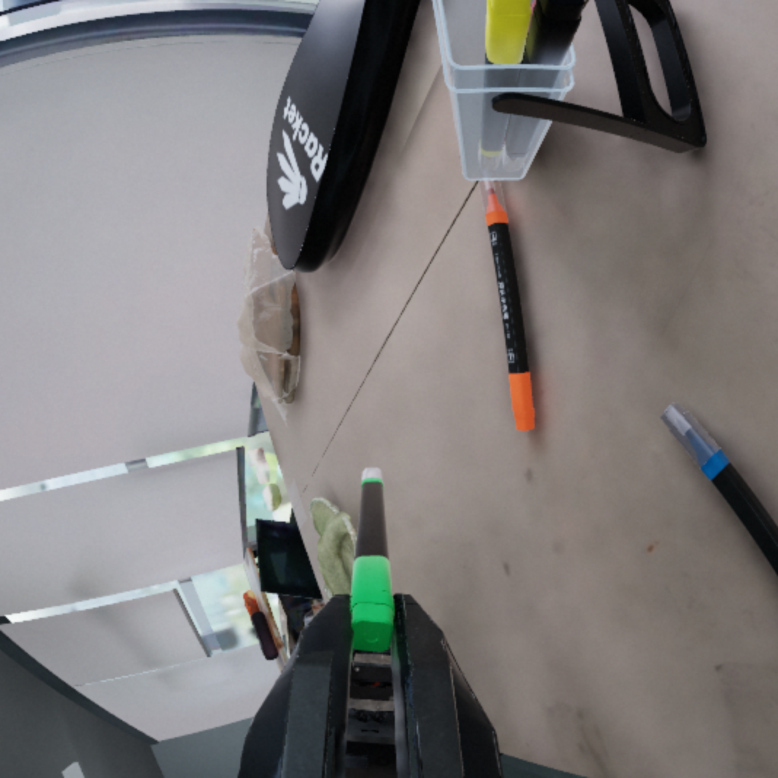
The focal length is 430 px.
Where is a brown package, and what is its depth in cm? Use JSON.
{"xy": [265, 343], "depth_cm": 56.0}
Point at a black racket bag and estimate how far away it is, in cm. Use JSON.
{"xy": [331, 105], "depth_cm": 28.4}
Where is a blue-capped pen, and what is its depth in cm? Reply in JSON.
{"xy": [769, 536], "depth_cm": 11.2}
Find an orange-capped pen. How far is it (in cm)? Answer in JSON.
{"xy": [506, 273], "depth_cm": 21.9}
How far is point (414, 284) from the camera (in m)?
0.32
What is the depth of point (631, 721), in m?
0.19
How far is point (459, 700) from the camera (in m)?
0.06
